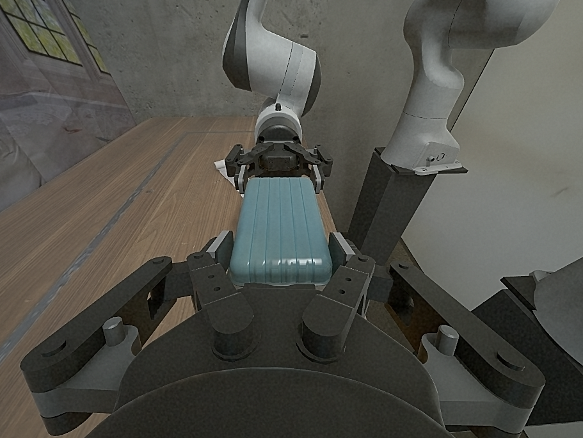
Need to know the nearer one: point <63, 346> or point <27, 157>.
point <63, 346>
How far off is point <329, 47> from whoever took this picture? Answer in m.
0.821m
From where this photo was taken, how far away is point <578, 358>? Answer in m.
0.275m
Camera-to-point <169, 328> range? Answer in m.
0.268m
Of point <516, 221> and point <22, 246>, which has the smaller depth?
point <22, 246>
